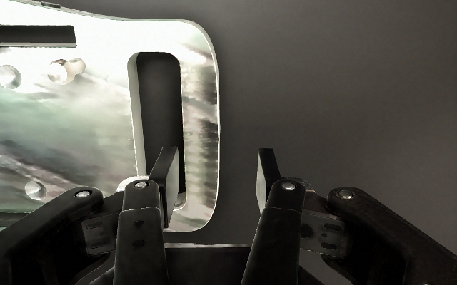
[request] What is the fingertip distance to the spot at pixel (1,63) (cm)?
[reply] 12.6 centimetres.
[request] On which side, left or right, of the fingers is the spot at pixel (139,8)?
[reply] Going by the photo, left.
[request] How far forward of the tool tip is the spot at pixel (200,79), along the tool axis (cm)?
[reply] About 3.0 centimetres, forward only.
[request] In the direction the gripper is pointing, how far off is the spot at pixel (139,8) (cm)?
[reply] About 5.0 centimetres along the axis.
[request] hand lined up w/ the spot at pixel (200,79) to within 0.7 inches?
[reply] No
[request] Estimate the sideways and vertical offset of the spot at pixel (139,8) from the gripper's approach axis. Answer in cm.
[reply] Move 4.4 centimetres left and 7.1 centimetres up.
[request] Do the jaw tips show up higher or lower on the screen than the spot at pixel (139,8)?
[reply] The jaw tips are lower in the picture.
